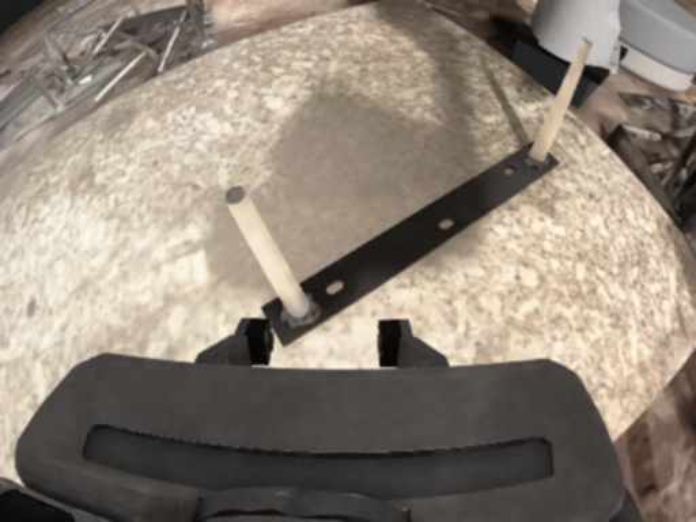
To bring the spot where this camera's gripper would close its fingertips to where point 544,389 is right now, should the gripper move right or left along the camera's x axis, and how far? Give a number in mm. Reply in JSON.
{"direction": "right", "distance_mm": 80}

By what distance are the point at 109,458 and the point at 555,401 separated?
14.4cm

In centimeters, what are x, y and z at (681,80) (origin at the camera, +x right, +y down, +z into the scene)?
(72.7, -39.3, 46.6)

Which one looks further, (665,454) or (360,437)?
(665,454)

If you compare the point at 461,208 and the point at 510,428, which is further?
the point at 461,208

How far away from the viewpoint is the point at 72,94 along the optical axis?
2.124 ft

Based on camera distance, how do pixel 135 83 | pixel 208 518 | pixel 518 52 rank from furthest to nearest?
pixel 135 83 → pixel 518 52 → pixel 208 518

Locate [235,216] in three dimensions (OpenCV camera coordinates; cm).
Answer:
(-5.1, -2.0, 15.8)

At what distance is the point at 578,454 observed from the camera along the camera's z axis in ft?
0.260

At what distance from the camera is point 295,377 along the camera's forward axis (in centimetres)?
11.7

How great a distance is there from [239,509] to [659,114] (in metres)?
0.820

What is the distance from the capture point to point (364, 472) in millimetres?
85

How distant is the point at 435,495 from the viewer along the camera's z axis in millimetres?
77

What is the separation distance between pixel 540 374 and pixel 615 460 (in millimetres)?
44

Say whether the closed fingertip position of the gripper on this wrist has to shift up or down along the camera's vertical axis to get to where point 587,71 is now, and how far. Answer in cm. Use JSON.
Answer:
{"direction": "up", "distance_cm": 32.8}

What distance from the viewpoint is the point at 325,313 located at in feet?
0.914

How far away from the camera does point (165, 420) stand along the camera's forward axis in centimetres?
9.5

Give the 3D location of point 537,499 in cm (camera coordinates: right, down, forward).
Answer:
(4.9, 6.1, 6.9)

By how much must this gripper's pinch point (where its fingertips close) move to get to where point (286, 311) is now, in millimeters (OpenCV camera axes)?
(-37, 6, 100)

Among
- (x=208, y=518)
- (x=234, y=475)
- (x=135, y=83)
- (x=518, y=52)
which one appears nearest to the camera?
(x=208, y=518)

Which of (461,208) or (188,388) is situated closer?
(188,388)

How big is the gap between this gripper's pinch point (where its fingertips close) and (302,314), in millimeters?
98

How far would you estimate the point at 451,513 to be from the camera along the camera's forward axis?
70 mm

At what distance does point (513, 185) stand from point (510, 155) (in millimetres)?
42

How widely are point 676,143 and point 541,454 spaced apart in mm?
693

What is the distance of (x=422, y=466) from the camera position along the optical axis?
8.6 cm

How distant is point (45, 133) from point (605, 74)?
44.55 inches
